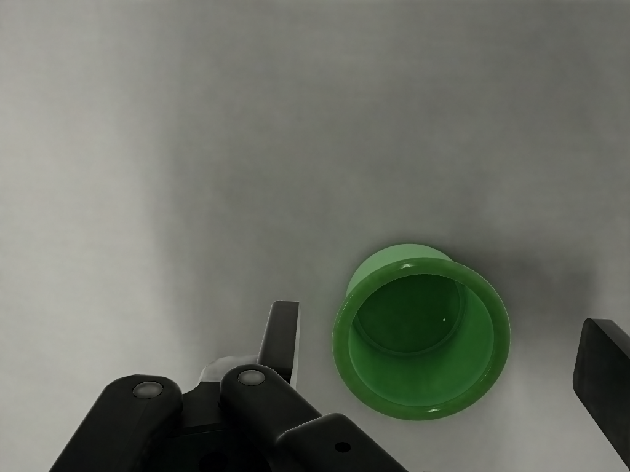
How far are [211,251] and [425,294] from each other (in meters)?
0.08

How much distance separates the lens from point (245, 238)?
0.716 ft

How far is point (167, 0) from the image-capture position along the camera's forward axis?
19.7 cm

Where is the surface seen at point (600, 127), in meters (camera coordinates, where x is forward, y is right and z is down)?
(0.206, 0.096, -0.037)

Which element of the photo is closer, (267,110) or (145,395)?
(145,395)

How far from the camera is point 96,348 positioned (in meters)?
0.23

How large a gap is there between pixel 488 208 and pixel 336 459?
5.75 inches

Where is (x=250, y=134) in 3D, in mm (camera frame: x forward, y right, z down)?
(208, -22, -34)

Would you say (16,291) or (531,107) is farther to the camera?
(16,291)

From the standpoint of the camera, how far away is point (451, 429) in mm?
238

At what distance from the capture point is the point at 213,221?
0.22 metres

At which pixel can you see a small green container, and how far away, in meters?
(403, 361), 0.223 meters

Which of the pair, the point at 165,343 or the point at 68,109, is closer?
the point at 68,109

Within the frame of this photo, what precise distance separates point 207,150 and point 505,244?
0.11 m

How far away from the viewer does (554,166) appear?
0.21 meters

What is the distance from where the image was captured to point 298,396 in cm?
10.9

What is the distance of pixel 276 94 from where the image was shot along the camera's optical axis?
0.20 meters

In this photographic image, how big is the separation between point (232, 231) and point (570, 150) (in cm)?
12.0
